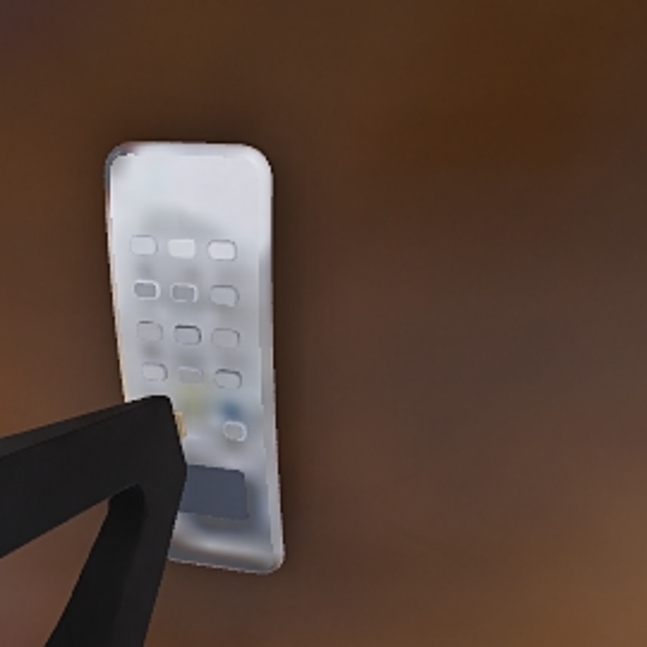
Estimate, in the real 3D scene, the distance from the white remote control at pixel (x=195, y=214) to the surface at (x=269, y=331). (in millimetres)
The Euclidean distance from the white remote control at pixel (x=195, y=214) to the surface at (x=269, y=331) measures 39 mm.

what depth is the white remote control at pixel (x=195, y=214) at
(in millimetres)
The range from the camera to the white remote control at pixel (x=195, y=214) is 201 mm.

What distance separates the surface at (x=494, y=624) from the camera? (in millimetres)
In this image, the depth of the surface at (x=494, y=624) is roughly 258 mm.

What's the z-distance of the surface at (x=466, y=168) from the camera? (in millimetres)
Relative to the camera, the surface at (x=466, y=168) sits at a depth of 199 mm.

